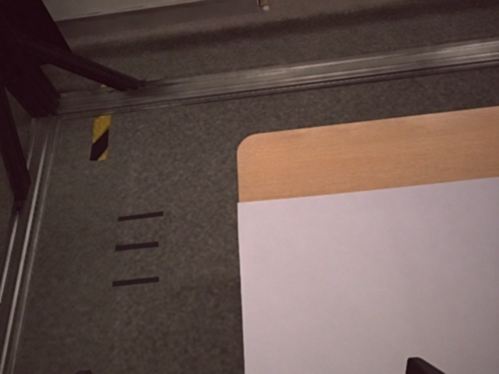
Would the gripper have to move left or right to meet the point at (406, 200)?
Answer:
right
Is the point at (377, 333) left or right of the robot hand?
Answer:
right
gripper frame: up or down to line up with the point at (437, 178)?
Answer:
down
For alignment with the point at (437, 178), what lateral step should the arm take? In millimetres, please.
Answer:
200 millimetres right
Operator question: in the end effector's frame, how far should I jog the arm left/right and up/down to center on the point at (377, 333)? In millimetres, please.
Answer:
111 millimetres right / 159 millimetres down
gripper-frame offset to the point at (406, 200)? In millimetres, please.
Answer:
156 millimetres right / 68 millimetres down / 308 millimetres forward
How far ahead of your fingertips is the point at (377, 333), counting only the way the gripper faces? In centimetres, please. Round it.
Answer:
~22 centimetres
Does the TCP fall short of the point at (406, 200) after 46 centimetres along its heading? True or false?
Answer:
false
